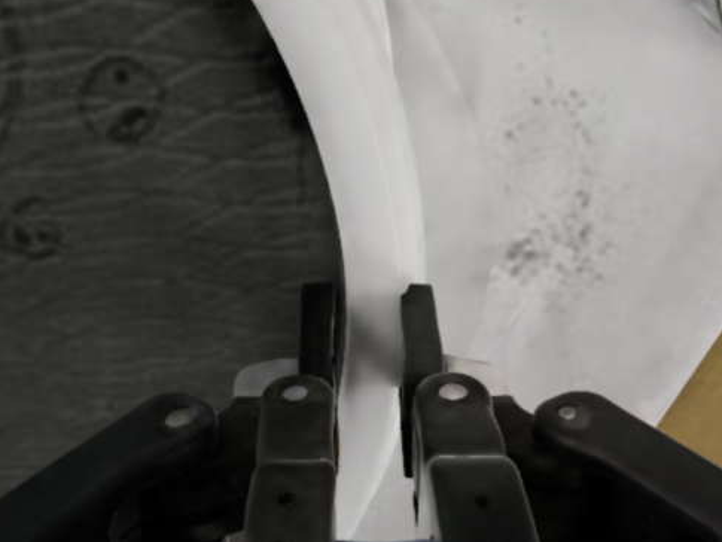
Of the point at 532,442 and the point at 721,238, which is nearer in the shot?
the point at 532,442

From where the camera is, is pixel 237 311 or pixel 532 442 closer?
pixel 532 442

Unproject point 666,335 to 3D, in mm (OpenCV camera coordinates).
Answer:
(133, 28, 391)

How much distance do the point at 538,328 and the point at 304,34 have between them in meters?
0.267

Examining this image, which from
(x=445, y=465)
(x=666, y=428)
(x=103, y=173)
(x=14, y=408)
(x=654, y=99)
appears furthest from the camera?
(x=666, y=428)

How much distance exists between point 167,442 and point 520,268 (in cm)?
27.2

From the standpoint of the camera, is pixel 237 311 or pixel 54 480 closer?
pixel 54 480

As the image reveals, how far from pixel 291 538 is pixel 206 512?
41mm

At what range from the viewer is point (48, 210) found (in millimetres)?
183

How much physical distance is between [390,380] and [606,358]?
0.793ft

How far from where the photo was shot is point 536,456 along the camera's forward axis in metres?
0.139

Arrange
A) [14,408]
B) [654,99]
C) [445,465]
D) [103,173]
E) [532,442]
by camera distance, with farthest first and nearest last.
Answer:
[654,99], [14,408], [103,173], [532,442], [445,465]

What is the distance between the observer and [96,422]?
8.19 inches

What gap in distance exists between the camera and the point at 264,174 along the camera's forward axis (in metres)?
0.180

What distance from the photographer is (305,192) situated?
0.182 meters

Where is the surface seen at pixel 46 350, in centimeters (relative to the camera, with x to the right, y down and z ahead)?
(-7.0, 1.8, 19.9)

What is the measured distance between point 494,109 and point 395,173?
192mm

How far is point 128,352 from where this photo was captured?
0.199m

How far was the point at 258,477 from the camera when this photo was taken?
0.121 metres

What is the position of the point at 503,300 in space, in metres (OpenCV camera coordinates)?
(0.063, 0.013, 0.392)

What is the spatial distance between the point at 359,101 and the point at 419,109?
19.6cm

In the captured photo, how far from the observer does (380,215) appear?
17.0cm

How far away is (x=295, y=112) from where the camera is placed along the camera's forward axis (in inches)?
6.85
